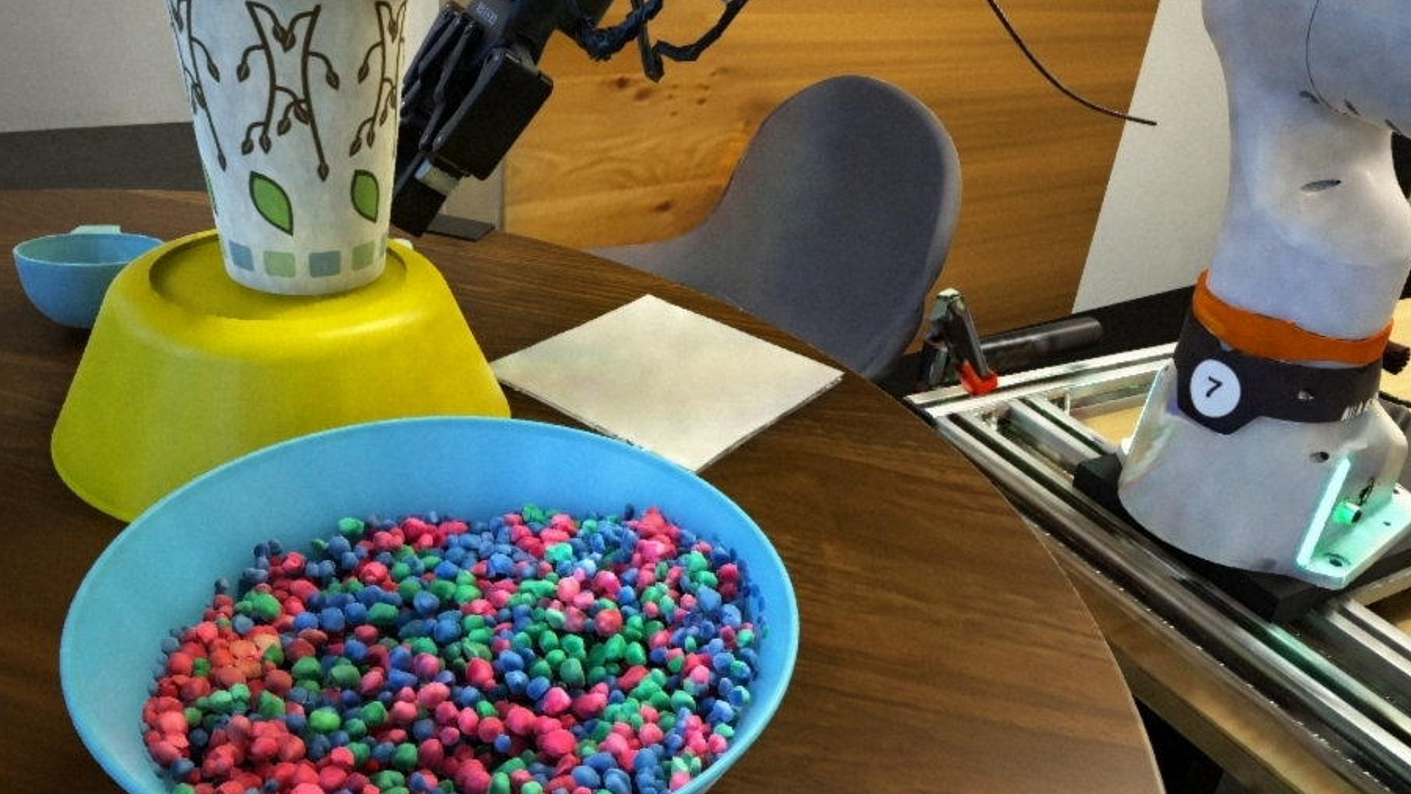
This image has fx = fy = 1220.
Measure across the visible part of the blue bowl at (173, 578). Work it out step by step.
Actual span ≈ 17.4 cm
Edges: (61, 642), (797, 642)
Span in pixels = 797 - 61 = 736 px
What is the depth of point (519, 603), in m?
0.344
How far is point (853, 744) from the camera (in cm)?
36.8
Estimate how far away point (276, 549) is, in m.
0.350
